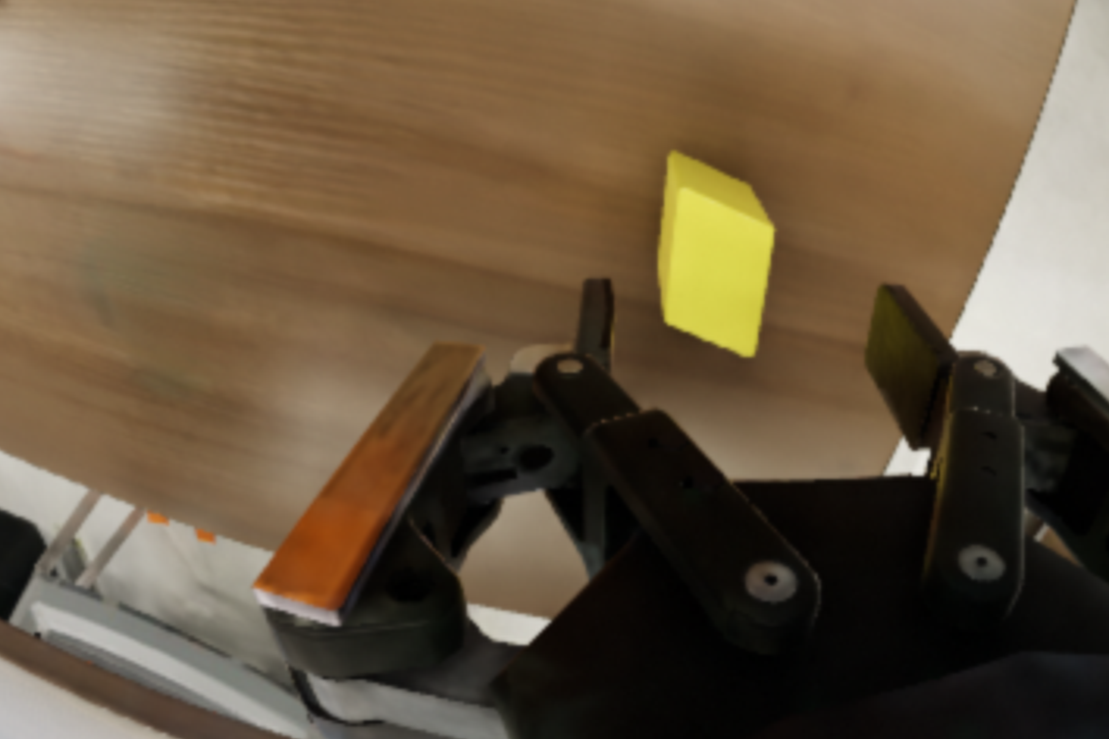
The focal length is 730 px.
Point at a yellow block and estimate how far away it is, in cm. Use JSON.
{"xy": [715, 208], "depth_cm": 18.5}
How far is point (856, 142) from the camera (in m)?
0.217
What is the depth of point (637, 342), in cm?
24.9
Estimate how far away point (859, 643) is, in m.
0.070
